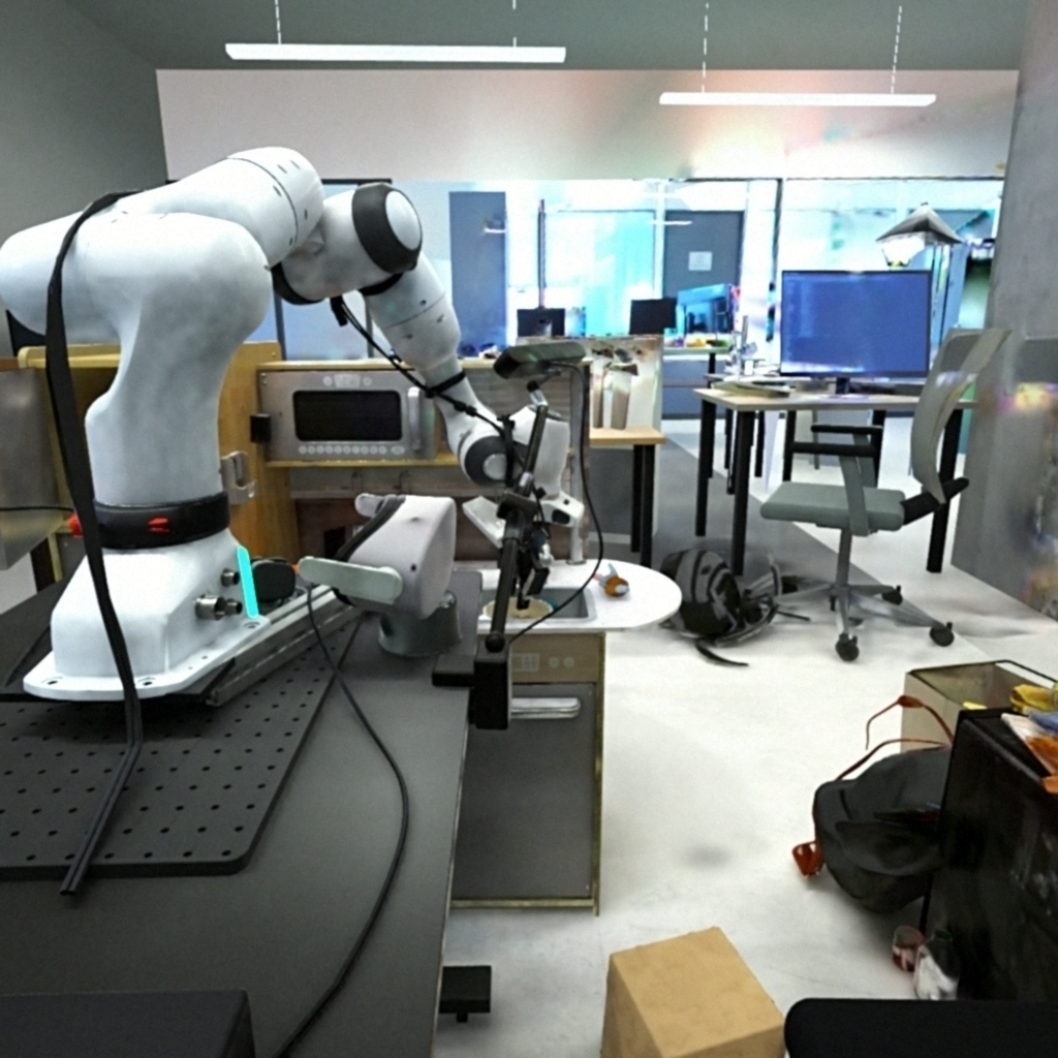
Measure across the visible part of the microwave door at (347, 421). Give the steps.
Actual size ≈ 16.3 cm
Edges: (347, 371), (347, 460)
Size in pixels = 460 - 371 = 89 px
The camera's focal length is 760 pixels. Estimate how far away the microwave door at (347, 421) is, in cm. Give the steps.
Depth = focal length · actual size / size in pixels = 760 · 16.3 / 89 = 139.2 cm
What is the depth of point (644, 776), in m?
1.846
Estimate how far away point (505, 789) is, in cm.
135.0
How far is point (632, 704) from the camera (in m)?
2.202
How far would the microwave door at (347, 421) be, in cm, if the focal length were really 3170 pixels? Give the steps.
Depth = focal length · actual size / size in pixels = 3170 · 16.3 / 89 = 580.6 cm
